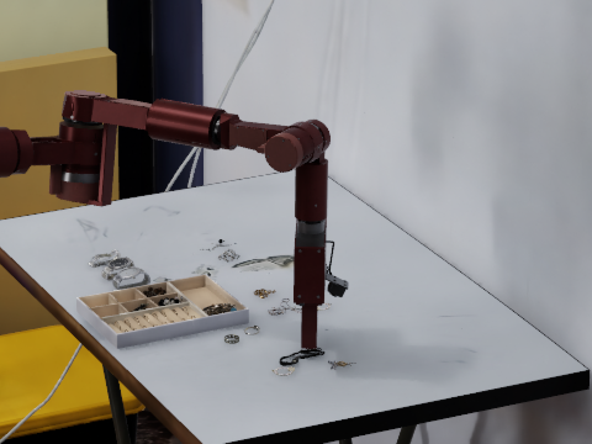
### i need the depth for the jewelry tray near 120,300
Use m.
4.47m.

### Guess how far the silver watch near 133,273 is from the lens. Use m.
4.52m.

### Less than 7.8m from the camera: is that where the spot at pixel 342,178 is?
Yes.

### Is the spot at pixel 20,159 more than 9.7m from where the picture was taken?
No.

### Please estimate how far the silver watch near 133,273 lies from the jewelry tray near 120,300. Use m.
0.06m.

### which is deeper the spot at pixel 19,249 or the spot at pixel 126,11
The spot at pixel 126,11.

